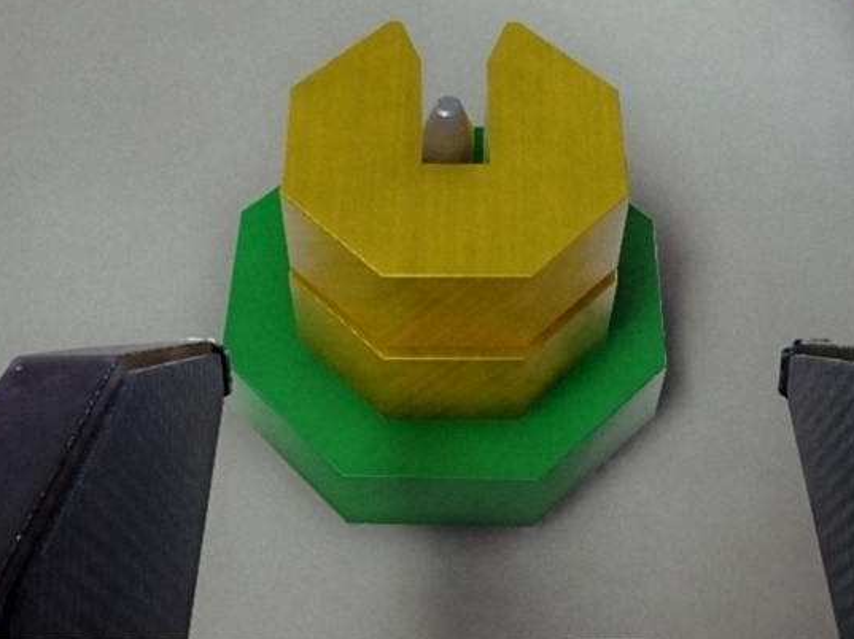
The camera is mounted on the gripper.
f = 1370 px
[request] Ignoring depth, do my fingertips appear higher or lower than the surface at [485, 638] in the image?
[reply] higher
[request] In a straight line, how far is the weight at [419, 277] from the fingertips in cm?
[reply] 2.5 cm
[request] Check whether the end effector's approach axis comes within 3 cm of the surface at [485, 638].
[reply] no
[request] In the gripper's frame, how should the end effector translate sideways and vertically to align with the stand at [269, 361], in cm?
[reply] left by 2.8 cm, then down by 2.2 cm
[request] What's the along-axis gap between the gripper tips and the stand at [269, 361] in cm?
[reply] 4.1 cm
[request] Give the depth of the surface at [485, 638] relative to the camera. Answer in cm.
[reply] 15.2 cm
